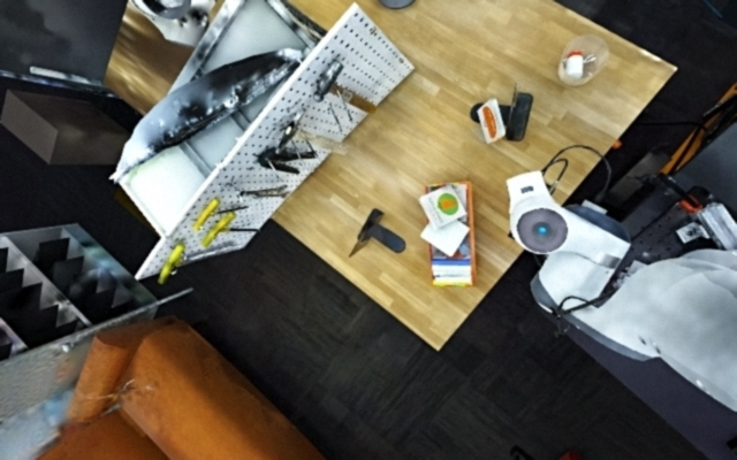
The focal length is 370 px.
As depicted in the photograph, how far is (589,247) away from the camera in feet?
1.868

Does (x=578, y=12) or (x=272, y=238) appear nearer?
(x=578, y=12)

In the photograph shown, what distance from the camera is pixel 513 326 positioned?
69.05 inches

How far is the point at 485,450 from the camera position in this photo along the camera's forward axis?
6.228 feet

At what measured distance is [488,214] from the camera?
1.004m

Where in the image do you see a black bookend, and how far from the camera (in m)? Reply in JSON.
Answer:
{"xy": [515, 123], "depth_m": 0.945}

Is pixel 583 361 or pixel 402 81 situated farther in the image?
pixel 583 361

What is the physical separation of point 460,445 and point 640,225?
1.557 metres

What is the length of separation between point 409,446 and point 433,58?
1.958 m

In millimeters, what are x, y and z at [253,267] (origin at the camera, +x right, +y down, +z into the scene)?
(-682, 223, 2223)

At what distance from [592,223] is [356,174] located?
679 millimetres

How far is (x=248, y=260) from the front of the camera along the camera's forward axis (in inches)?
87.79

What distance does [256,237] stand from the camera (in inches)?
85.95

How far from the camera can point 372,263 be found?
1.144m

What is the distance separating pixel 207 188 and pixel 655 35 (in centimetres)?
167.6

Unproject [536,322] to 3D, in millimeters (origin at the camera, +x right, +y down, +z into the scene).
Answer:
(770, 426, 1716)

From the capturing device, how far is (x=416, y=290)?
110.9 cm

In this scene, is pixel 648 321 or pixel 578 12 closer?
pixel 648 321
